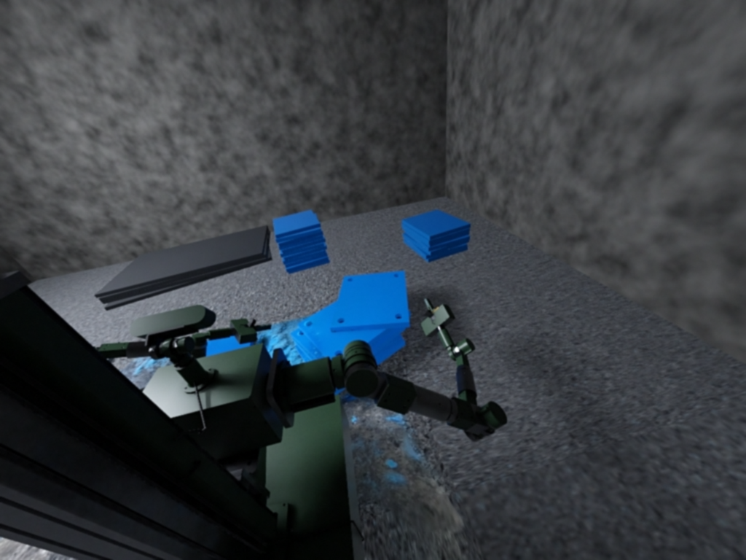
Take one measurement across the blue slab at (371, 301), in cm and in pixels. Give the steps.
True span ≈ 41.3 cm
Opposite edges: (336, 305), (407, 298)
Apparent span = √((407 − 336)² + (305 − 298)²) = 71 px
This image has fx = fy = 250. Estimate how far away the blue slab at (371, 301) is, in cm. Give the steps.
Distance from the camera = focal length × true span / apparent span = 250 × 41.3 / 71 = 145.4 cm
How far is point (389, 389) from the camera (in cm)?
60.5
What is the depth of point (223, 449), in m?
0.616
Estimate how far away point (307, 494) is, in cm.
74.2
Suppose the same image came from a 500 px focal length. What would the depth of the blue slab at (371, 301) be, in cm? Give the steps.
Distance from the camera = focal length × true span / apparent span = 500 × 41.3 / 71 = 290.8 cm
